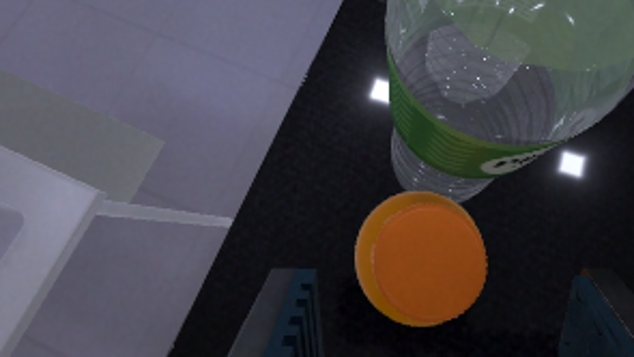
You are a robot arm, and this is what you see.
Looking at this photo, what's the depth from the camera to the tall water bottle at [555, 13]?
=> 49 mm
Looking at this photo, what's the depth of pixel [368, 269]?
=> 121 mm
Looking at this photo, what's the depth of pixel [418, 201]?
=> 121 mm
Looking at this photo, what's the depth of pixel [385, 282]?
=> 92 mm
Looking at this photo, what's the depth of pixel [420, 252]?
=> 91 mm
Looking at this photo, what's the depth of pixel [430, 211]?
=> 92 mm
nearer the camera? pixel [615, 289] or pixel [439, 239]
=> Pixel [615, 289]
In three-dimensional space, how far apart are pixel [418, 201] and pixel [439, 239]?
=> 32 mm
